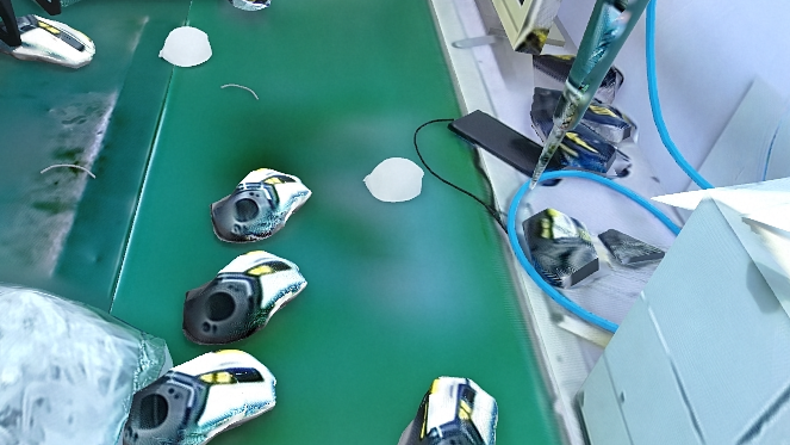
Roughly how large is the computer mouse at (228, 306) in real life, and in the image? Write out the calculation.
Actual span ~ 12.6 cm
Edges: (185, 337), (292, 262)
Span in the image = sqrt((292 - 185)**2 + (337 - 262)**2) = 131 px
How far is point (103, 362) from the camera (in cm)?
52.7
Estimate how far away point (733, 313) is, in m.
0.452
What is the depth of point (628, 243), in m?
0.843
